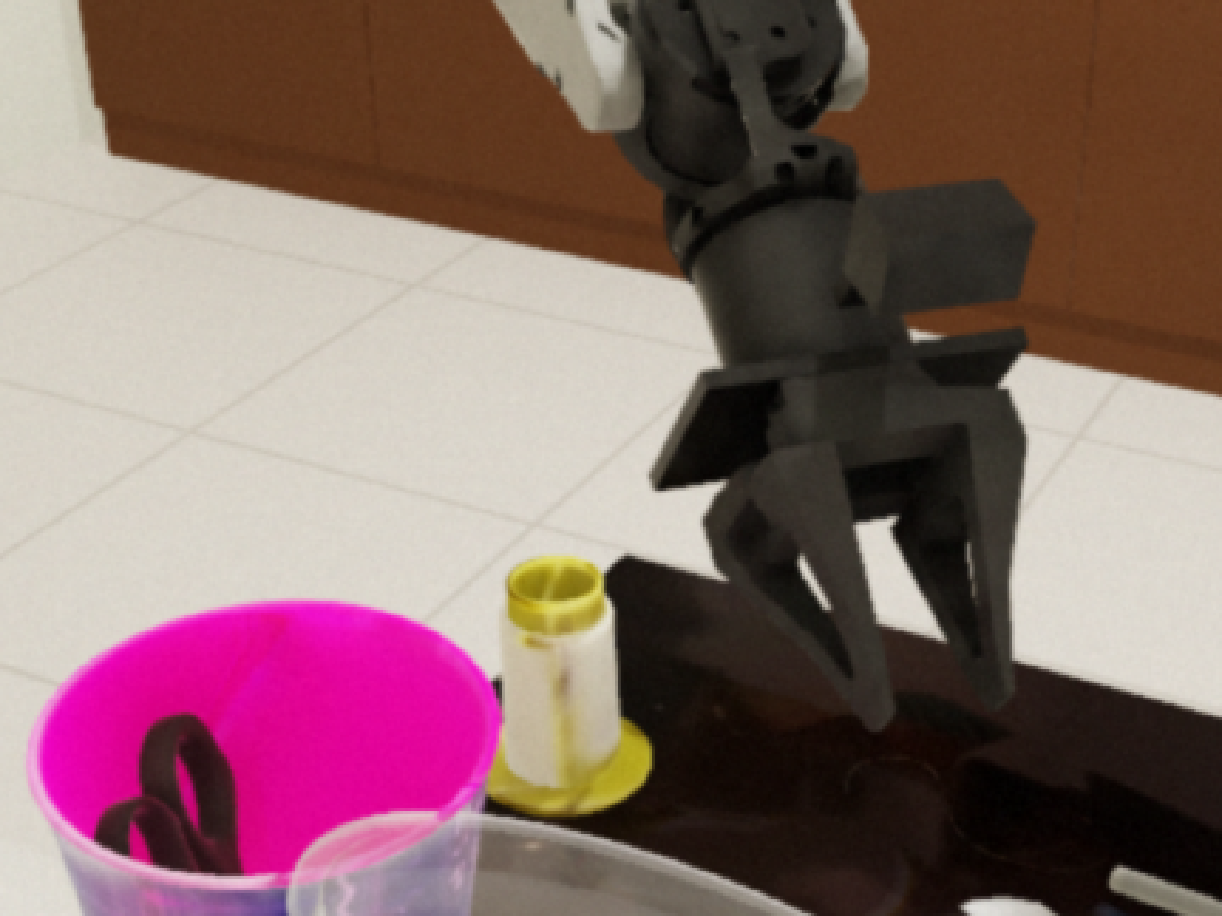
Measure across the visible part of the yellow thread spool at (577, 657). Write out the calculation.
Physical size ~ 8.0 cm
Edge pixels: (565, 816), (585, 559)
Apparent size = sqrt((585 - 565)**2 + (816 - 559)**2) = 258 px
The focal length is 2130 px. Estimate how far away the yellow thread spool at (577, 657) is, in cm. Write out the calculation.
Distance from the camera = focal length * physical size / apparent size = 2130 * 8.0 / 258 = 66.0 cm
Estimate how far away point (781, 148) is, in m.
0.62
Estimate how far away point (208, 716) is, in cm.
49.6
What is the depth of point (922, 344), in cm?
61.5
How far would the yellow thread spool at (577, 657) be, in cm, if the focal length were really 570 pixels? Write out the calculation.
Distance from the camera = focal length * physical size / apparent size = 570 * 8.0 / 258 = 17.7 cm
